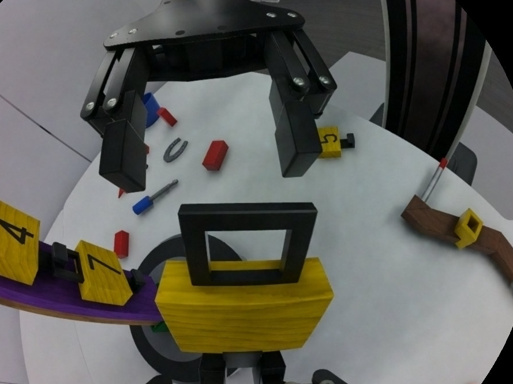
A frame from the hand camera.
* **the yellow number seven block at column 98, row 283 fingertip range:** 8 cm
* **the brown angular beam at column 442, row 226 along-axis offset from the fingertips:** 5 cm
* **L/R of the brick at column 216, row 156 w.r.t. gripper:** Left
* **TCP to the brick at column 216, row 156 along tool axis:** 20 cm
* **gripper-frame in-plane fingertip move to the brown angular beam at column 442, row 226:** Right by 17 cm, then up by 4 cm
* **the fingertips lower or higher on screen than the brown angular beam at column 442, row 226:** Lower
